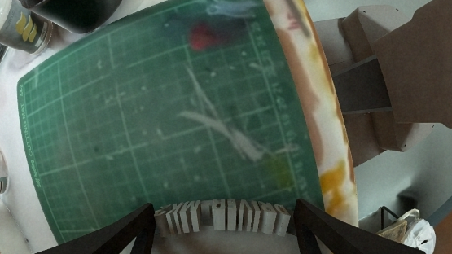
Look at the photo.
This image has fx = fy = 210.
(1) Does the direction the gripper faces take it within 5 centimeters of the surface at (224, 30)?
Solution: no
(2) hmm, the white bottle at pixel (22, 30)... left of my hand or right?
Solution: For the white bottle at pixel (22, 30), it's left.
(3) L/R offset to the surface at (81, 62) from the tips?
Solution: Maybe 10 centimeters left.
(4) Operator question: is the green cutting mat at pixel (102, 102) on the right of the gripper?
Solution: no
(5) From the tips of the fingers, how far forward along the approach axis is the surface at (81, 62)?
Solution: Roughly 4 centimeters ahead of the tips.
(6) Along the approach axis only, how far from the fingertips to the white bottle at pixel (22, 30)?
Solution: It's 2 centimeters.
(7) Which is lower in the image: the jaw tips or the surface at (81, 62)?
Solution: In the image, the jaw tips appear lower than the surface at (81, 62).
